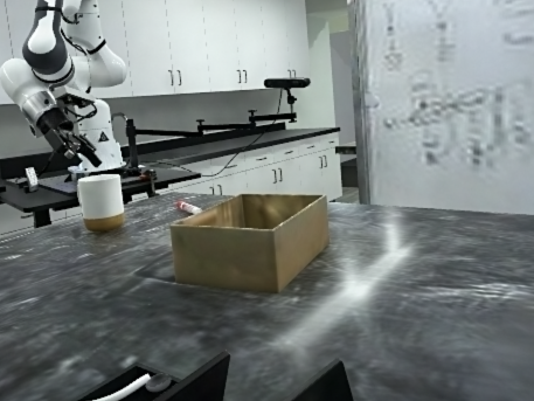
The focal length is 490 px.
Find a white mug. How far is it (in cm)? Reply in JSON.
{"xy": [104, 192], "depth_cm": 105.1}
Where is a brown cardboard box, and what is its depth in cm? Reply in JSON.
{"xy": [275, 246], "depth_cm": 63.9}
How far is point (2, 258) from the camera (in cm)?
92.3
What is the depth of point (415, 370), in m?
0.445
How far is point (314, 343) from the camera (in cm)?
50.8
